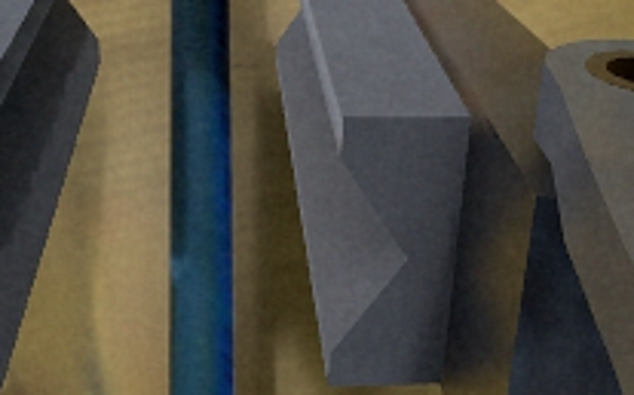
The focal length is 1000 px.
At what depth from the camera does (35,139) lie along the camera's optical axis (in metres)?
0.085

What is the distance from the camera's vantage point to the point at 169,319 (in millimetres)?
128

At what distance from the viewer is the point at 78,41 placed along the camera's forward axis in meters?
0.109

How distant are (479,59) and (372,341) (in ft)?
0.064

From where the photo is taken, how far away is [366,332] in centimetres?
6.4

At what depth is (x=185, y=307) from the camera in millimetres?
126

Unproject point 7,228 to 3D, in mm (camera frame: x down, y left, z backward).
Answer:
(2, 22, -73)

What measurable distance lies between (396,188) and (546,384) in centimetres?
1.5

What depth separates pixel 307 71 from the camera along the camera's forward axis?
0.332ft

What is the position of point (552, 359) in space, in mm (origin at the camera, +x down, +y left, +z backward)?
(8, -12, -50)

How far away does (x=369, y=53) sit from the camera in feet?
0.220

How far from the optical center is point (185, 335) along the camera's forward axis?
12.5cm

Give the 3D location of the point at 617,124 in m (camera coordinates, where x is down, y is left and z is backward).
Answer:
(-0.003, -0.013, -0.042)

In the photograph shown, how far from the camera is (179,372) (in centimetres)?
12.5
